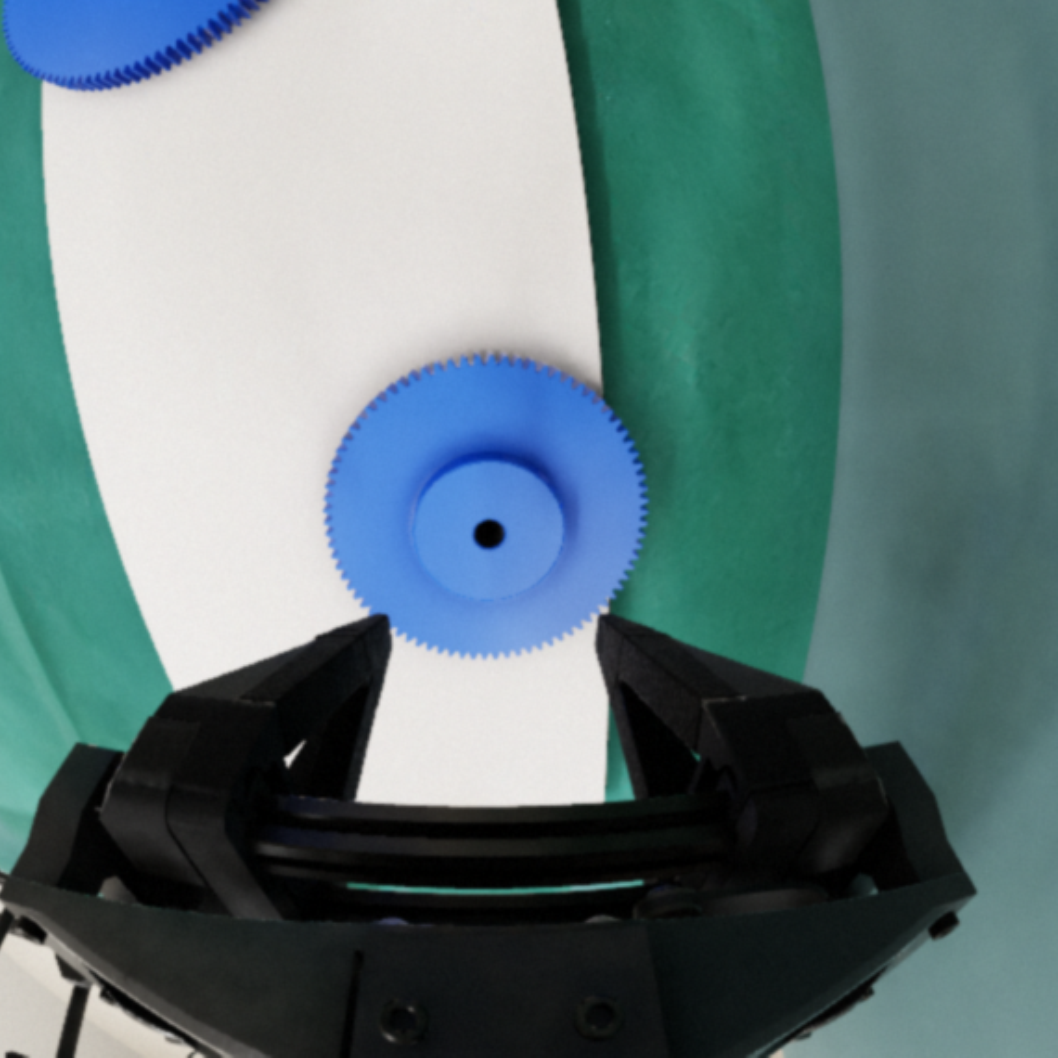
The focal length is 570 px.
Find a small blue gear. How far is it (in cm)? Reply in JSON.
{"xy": [461, 505], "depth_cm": 19.2}
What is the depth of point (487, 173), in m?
0.173
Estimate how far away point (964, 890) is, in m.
0.050
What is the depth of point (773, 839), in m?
0.066
